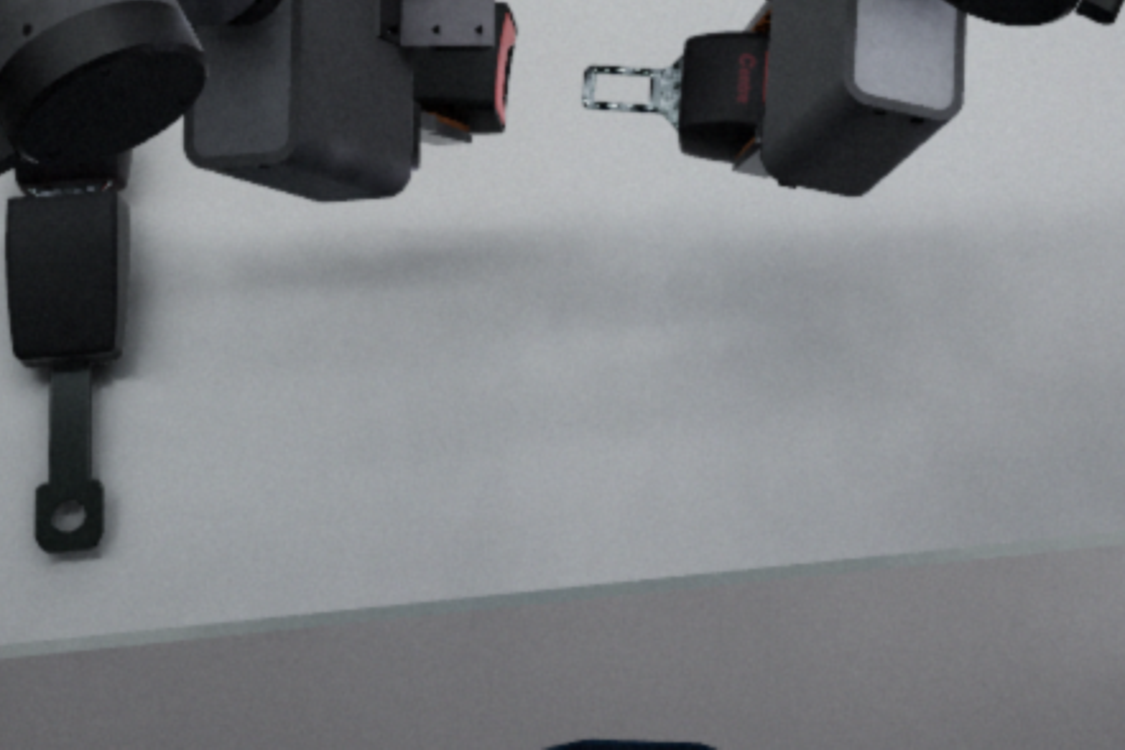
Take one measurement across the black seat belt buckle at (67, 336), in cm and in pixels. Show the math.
Real size ≈ 15.9 cm
Endpoints: (67, 193), (67, 553)
Size in pixels = 553 − 193 = 360 px
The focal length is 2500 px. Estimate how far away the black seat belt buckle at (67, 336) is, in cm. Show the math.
Distance from the camera = focal length × real size ÷ size in pixels = 2500 × 15.9 ÷ 360 = 110.4 cm
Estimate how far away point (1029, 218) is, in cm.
116.5
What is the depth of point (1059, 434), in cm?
112.4
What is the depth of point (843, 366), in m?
1.133
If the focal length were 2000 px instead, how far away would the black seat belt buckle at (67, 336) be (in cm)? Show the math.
Distance from the camera = focal length × real size ÷ size in pixels = 2000 × 15.9 ÷ 360 = 88.3 cm
